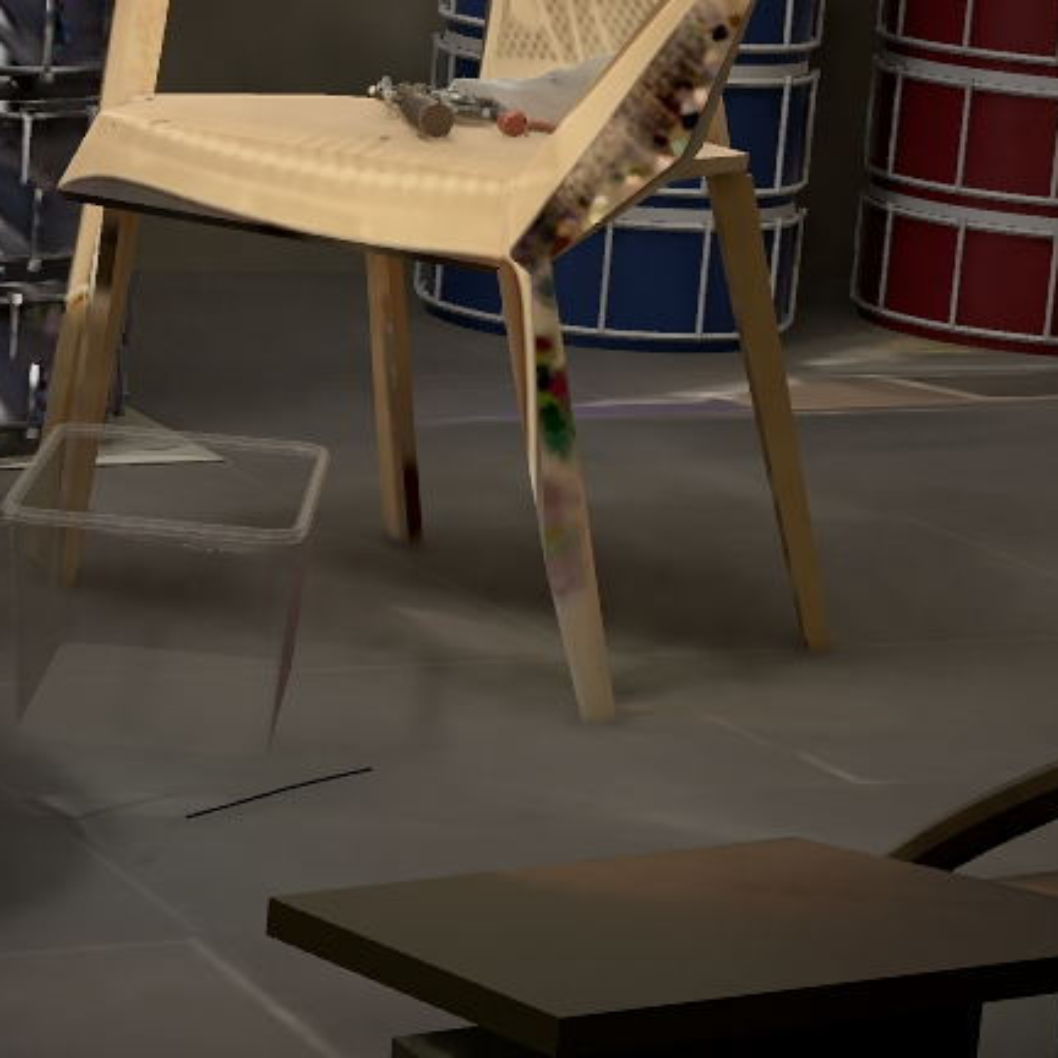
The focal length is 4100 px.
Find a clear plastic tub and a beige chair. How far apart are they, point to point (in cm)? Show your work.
Clear plastic tub: pixel (101, 615), depth ~ 284.8 cm
Beige chair: pixel (385, 175), depth ~ 312.7 cm
Difference in the image plane ~ 37.8 cm
Depth difference = 312.7 - 284.8 = 27.9 cm
Distance = sqrt(difference in the image plane**2 + depth difference**2) = sqrt(37.8**2 + 27.9**2) = 47.0 cm
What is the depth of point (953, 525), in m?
3.935
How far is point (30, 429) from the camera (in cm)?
383.1
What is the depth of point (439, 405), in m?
4.336
